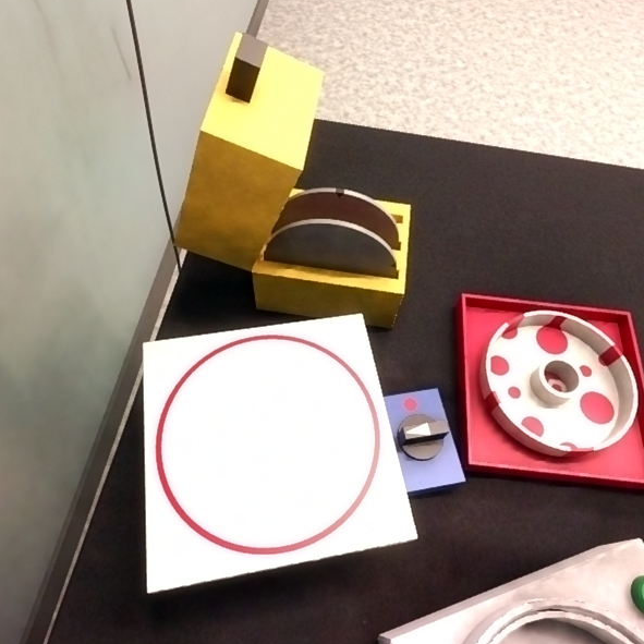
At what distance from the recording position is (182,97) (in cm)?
125.4

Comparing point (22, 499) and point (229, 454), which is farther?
point (22, 499)

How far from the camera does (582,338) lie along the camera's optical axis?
0.461 m

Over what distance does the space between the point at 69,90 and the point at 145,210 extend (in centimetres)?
37.9

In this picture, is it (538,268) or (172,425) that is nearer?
(172,425)

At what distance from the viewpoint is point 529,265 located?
0.512m

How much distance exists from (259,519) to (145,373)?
0.389 ft

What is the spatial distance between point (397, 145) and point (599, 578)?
0.460 metres

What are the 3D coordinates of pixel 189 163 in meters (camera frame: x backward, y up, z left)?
(-1.386, 0.426, 0.358)

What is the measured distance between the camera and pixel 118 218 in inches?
39.68

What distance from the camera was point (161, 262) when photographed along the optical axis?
128.5 centimetres

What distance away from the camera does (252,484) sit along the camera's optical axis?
0.301 meters

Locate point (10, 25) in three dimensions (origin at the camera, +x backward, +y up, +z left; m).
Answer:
(-0.627, 0.359, 0.377)

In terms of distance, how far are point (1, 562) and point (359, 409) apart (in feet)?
2.518

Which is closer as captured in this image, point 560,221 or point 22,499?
point 560,221

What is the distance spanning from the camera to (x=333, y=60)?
1838 millimetres

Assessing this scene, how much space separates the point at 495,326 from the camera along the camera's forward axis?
47.1 centimetres
